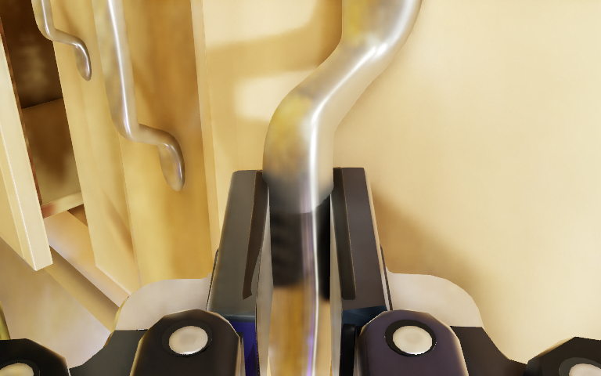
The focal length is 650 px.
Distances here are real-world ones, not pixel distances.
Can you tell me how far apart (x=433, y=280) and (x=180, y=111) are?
187 mm

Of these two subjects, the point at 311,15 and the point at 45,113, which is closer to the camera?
the point at 311,15

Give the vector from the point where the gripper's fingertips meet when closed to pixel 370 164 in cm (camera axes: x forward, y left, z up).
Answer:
(0.4, -1.4, 1.0)

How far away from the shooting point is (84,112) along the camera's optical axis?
43.1cm

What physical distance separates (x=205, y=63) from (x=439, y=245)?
72 mm

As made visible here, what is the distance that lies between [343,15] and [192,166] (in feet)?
0.552

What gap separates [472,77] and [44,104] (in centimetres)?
72.0

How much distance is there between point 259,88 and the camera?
140 mm

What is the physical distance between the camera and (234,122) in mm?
151

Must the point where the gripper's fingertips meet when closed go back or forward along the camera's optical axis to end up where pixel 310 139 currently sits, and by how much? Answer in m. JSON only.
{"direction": "back", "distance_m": 0.020}

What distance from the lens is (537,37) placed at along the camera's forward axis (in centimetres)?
9.1

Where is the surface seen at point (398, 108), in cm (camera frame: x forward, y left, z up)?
(11.3, -1.7, 1.4)

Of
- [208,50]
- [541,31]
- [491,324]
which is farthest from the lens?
[208,50]

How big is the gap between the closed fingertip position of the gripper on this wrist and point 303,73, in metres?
0.029

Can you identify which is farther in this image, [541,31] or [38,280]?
[38,280]

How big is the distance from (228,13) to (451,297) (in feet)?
0.268

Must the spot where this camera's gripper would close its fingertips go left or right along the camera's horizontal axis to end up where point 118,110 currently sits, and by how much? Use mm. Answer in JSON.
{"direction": "left", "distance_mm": 69}

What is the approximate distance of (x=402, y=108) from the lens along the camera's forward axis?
0.113 metres

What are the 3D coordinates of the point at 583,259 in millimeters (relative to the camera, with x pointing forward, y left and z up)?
(97, -42, -11)

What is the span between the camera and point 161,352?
0.073 metres

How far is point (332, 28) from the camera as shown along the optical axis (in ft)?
0.388

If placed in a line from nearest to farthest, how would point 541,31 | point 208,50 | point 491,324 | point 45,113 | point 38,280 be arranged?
point 541,31
point 491,324
point 208,50
point 38,280
point 45,113

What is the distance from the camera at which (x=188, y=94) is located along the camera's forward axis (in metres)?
0.251

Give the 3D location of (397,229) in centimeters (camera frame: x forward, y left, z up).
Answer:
(12.4, -1.9, -0.8)

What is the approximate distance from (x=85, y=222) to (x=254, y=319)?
513mm

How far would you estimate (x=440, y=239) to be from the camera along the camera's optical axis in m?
0.117

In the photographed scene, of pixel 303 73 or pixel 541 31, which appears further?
pixel 303 73
